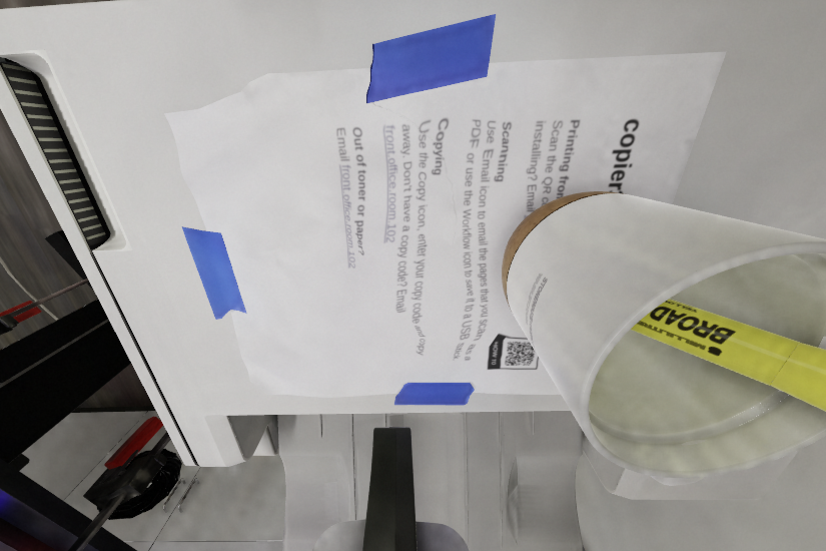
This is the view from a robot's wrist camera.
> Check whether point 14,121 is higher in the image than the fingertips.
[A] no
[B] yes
[B] yes
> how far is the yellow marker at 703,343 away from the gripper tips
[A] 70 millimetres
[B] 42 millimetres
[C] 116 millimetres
[C] 116 millimetres
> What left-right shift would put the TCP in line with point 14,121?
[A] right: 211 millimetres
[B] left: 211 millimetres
[B] left: 211 millimetres
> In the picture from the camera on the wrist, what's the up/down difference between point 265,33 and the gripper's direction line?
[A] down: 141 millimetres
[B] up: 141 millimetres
[B] up: 141 millimetres
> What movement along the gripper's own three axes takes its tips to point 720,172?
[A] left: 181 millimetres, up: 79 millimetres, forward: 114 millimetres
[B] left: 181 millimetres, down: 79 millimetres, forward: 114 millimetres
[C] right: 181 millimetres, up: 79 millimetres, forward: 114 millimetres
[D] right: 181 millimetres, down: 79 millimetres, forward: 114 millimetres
[C] right: 181 millimetres, up: 79 millimetres, forward: 114 millimetres
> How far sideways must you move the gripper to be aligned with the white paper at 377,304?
left: 12 millimetres
